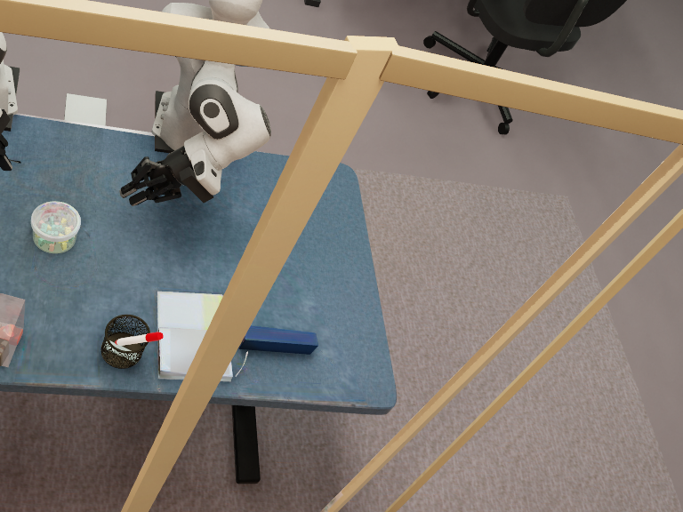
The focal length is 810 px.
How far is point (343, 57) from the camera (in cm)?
75.0
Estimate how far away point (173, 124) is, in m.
1.956
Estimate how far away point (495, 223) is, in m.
3.365
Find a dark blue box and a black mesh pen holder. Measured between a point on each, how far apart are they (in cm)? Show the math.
Dark blue box: at (291, 343), depth: about 173.5 cm
Black mesh pen holder: at (124, 362), depth: about 163.5 cm
Gap in the image plane: about 33.2 cm
Depth gap = 173.5 - 163.5 = 10.0 cm
Straight-line distance = sqrt(gap in the image plane^2 + depth gap^2) = sqrt(33.2^2 + 10.0^2) = 34.7 cm
